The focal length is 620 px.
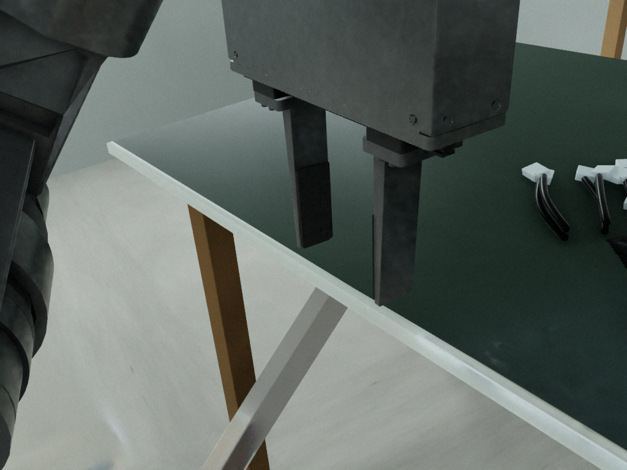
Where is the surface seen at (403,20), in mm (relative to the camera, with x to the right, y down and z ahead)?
(33, -78, 225)

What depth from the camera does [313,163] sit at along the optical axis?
1.172 ft

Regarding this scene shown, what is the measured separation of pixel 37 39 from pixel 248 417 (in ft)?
2.022

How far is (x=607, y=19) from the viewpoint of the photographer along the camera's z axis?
183.6cm

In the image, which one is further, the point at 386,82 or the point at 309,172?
the point at 309,172

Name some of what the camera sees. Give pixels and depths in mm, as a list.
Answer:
- long grey bar [296,355]: 777 mm

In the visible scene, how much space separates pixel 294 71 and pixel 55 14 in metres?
0.119

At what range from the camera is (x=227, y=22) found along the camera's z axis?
0.339 meters

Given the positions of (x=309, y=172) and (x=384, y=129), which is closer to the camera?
(x=384, y=129)

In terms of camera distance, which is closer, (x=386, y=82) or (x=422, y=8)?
(x=422, y=8)

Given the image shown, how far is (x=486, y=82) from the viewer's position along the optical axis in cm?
23.8

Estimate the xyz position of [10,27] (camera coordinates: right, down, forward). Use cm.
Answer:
(-11.5, -7.9, 23.4)

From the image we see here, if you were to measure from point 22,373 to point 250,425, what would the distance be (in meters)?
0.597

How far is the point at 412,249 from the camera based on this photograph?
0.318 meters

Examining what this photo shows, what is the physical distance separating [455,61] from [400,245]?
111 millimetres

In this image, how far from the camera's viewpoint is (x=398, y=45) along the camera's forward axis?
231mm

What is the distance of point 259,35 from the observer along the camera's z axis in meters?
0.314

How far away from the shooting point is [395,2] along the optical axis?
0.225 metres
